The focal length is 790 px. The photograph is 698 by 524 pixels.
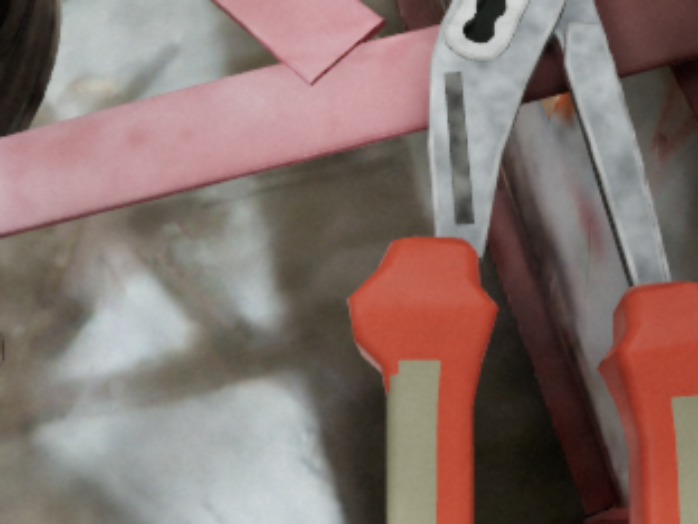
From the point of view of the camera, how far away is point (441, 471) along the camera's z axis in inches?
5.99

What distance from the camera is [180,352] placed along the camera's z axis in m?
0.554

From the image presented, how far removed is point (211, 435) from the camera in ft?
1.759

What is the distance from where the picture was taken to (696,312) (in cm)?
15.6

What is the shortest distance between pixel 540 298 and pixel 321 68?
1.206ft

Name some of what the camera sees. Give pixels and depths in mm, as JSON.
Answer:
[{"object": "red handled pliers", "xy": [540, 3], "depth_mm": 189}]

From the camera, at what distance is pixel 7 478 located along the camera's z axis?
53.0 cm

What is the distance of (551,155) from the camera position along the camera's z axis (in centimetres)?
42.9

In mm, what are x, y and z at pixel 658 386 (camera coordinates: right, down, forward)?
(62, 27, 153)

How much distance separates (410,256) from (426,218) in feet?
1.357

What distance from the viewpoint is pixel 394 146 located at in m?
0.594

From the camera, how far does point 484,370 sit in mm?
541

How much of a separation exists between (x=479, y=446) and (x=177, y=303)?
0.233 m

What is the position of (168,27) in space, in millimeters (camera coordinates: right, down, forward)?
(-154, -193, 636)
